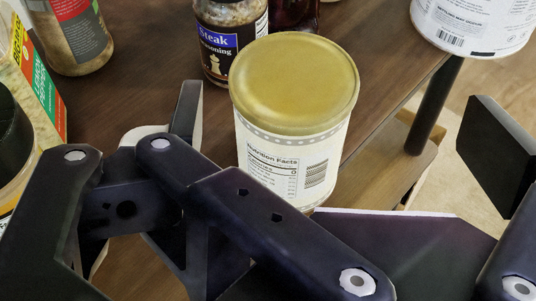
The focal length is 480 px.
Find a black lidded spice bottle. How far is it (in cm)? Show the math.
Location: (74, 47)
Edges: (33, 30), (98, 7)
Apparent size = √((98 - 33)² + (30 - 7)²) = 69 px
Physical size ≈ 5.2 cm
Distance = focal length · physical size / apparent size = 480 · 5.2 / 69 = 36.2 cm
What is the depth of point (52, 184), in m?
0.10
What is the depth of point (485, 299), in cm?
7.3
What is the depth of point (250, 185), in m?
0.09
